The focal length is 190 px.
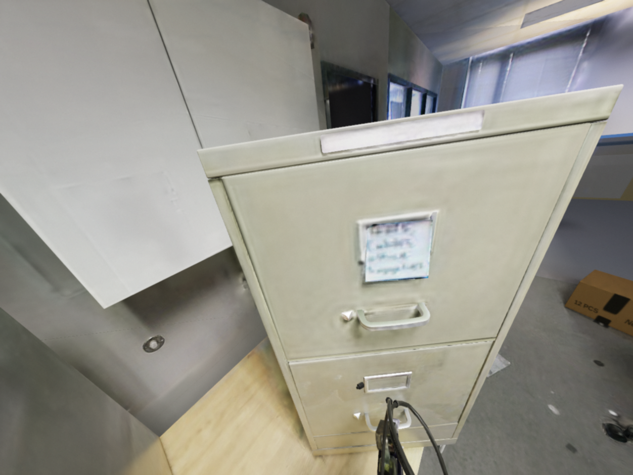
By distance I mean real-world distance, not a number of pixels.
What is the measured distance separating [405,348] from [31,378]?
61.7cm

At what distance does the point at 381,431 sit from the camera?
307mm

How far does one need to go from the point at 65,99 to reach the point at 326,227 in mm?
604

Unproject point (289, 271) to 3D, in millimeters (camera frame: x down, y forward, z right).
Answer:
(43, 236, -35)

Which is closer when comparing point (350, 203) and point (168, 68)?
point (350, 203)

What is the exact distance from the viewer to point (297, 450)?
0.53m

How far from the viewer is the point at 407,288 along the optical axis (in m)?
0.25

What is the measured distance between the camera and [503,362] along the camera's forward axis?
1.42 metres

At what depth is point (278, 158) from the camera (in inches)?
7.08

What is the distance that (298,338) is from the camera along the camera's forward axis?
0.29m

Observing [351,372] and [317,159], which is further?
[351,372]

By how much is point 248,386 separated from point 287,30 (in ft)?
4.45

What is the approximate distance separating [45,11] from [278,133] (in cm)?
55.3

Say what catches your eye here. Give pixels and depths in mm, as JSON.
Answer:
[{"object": "paper note", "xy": [398, 242], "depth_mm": 217}]

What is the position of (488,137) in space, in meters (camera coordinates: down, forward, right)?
(-0.094, 0.176, 0.162)

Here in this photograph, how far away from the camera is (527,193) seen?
0.20 m

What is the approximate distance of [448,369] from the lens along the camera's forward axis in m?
0.35

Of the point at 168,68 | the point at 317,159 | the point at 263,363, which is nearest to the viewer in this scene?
the point at 317,159
